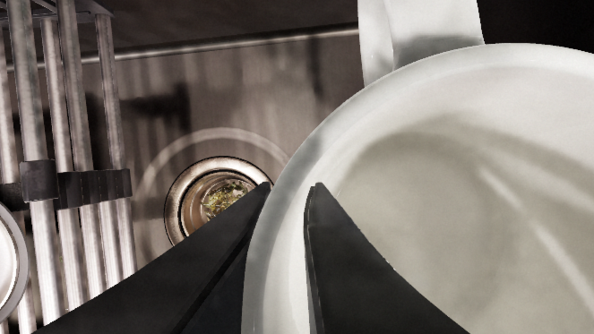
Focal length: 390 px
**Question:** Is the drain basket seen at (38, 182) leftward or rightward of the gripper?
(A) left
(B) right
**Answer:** (A) left

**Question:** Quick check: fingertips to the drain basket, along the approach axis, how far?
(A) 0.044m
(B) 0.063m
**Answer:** (B) 0.063m

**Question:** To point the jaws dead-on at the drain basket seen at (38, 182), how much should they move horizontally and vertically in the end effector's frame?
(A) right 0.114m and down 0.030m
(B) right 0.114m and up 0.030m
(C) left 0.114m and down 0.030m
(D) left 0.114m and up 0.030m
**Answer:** (C) left 0.114m and down 0.030m

